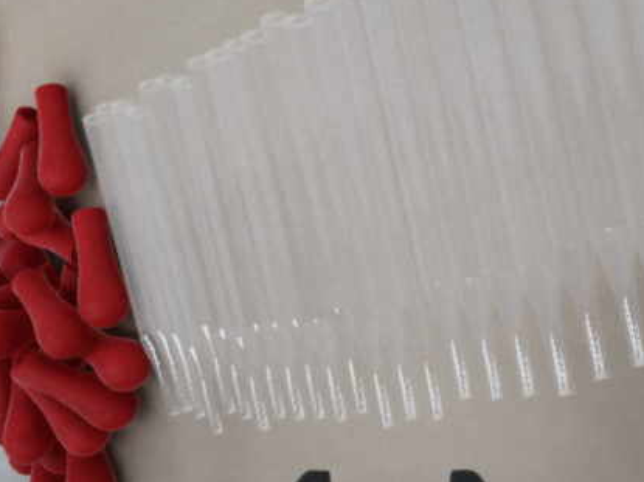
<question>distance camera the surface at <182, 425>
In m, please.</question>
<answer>The z-distance from the camera to the surface at <182, 425> is 0.263 m.</answer>
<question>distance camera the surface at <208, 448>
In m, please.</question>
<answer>The z-distance from the camera to the surface at <208, 448> is 0.254 m.</answer>
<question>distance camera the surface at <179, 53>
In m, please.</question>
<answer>The z-distance from the camera to the surface at <179, 53> is 0.248 m.</answer>
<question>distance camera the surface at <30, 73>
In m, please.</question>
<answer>The z-distance from the camera to the surface at <30, 73> is 0.317 m.</answer>
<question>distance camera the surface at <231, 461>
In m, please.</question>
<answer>The z-distance from the camera to the surface at <231, 461> is 0.246 m.</answer>
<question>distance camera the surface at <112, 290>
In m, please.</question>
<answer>The z-distance from the camera to the surface at <112, 290> is 0.269 m.</answer>
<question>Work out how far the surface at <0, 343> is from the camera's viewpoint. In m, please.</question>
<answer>The surface at <0, 343> sits 0.277 m from the camera.</answer>
